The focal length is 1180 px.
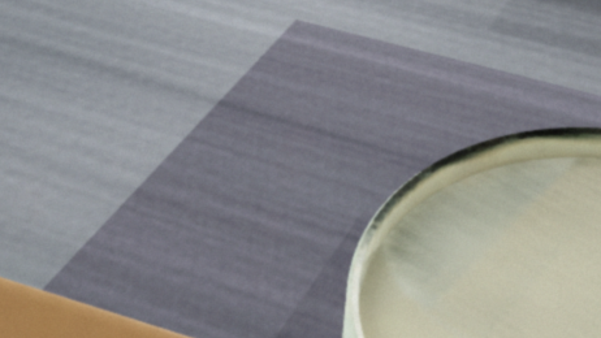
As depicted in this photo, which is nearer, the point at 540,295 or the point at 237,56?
the point at 540,295

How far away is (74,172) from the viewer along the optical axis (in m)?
1.66

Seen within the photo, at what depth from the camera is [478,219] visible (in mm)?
127

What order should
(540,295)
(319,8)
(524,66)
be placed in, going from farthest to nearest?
(319,8), (524,66), (540,295)

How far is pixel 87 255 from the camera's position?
5.009ft

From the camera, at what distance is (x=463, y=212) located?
0.418ft

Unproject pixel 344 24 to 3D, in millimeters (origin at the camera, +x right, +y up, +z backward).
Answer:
(72, 241, -1948)

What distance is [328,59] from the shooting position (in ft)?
6.13

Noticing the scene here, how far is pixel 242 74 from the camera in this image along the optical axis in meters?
1.84

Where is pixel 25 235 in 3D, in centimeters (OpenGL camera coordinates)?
(-36.0, -8.8, -155.9)

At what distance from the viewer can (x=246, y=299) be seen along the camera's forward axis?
1.46m

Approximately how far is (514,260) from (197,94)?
169.3cm

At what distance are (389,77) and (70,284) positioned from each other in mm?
614

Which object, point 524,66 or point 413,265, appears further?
point 524,66

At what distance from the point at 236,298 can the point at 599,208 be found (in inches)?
53.00

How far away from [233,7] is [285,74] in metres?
0.22

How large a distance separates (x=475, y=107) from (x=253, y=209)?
39.7cm

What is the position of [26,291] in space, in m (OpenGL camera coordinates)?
(-0.057, -0.026, -0.250)

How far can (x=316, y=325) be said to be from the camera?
4.661ft

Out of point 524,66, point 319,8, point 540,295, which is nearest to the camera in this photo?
point 540,295

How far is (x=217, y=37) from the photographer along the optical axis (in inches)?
75.79

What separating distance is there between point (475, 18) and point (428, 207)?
1863 millimetres
